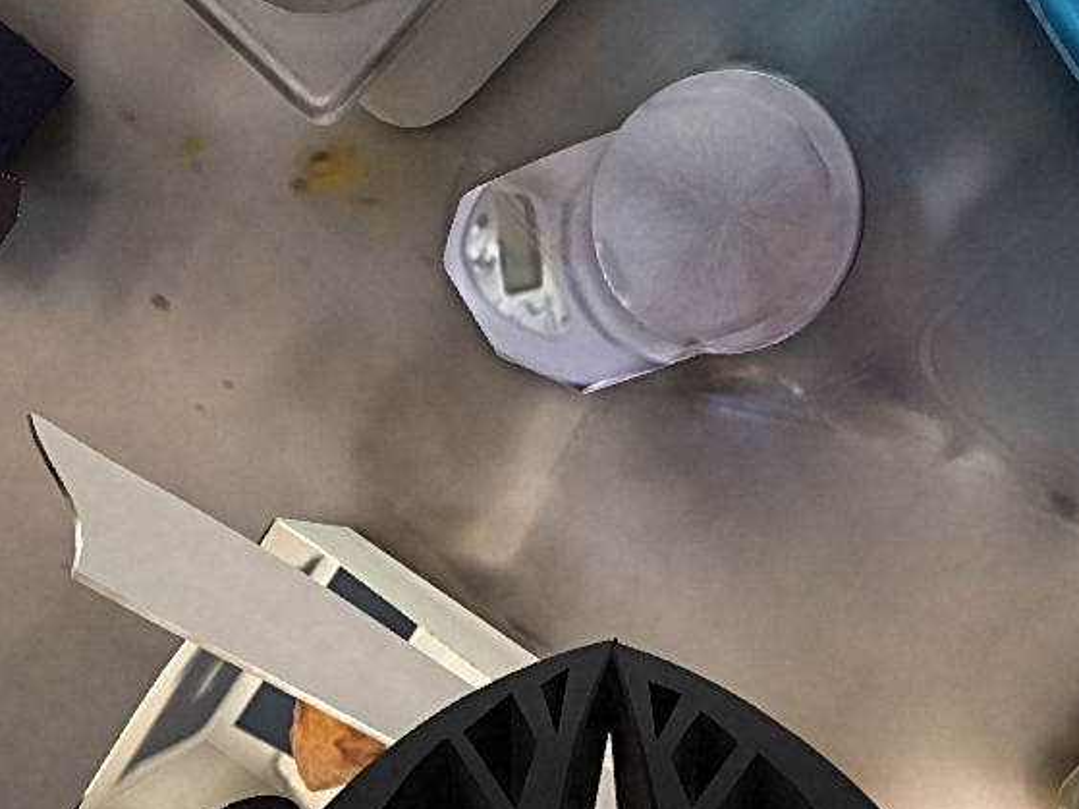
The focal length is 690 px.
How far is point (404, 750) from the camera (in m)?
0.072
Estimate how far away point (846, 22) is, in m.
0.271
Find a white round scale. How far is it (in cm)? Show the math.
Location: (663, 209)
Opposite edges: (488, 338), (850, 146)
Apparent span = √((850 − 488)² + (338 − 146)²) = 410 px
Actual span ≈ 14.7 cm
Distance = focal length × actual span / apparent span = 690 × 14.7 / 410 = 24.7 cm
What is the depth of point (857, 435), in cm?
28.1
